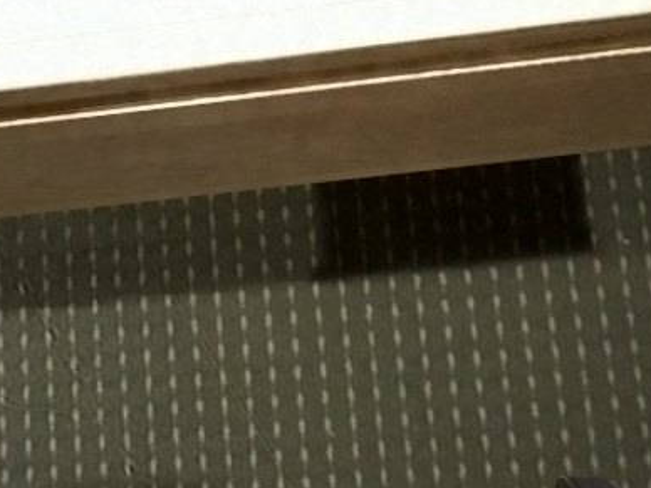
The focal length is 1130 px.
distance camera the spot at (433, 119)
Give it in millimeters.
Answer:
roughly 525mm
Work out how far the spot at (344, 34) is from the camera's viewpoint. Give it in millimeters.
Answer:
roughly 424mm
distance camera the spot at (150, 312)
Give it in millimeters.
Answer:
roughly 1154mm
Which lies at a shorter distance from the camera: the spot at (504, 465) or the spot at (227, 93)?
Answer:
the spot at (227, 93)
